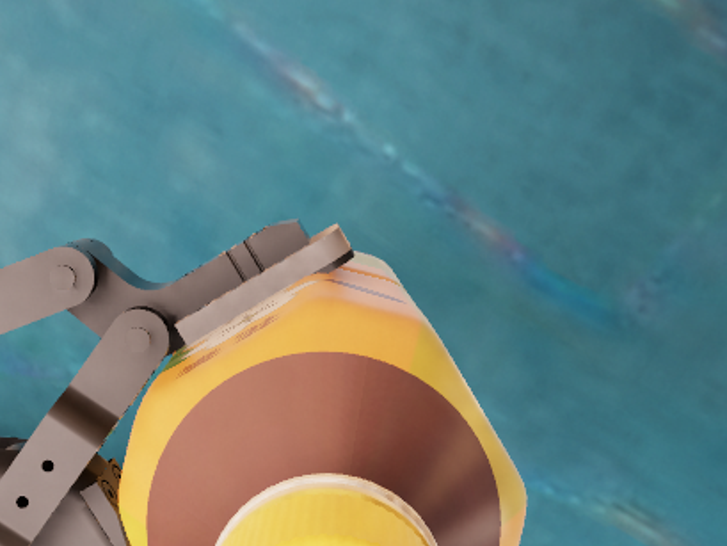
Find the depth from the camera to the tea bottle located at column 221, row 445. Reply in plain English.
I'd estimate 0.170 m.
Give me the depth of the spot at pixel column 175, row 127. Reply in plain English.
0.452 m, roughly.
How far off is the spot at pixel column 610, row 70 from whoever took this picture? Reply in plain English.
Close to 0.390 m.
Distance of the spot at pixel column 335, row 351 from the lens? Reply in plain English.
About 0.178 m.
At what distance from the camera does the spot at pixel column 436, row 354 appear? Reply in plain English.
Depth: 0.186 m.
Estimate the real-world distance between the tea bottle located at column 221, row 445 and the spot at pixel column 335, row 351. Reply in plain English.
About 0.023 m, straight-line.
